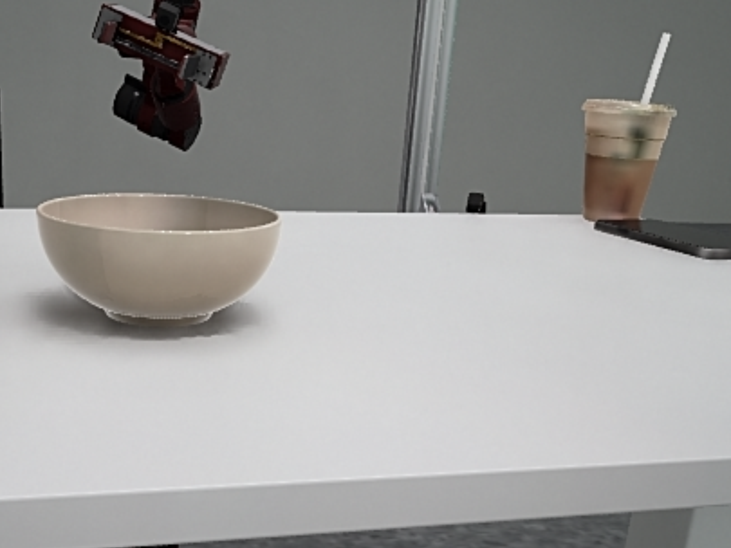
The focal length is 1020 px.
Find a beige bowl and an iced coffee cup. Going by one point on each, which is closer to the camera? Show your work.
Beige bowl: at (154, 265), depth ≈ 56.9 cm
Iced coffee cup: at (609, 184), depth ≈ 110.9 cm
Compare the depths: 56.9 < 110.9
Closer: beige bowl
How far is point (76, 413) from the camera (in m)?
0.471
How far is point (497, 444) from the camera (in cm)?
46.0
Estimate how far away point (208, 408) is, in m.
0.487
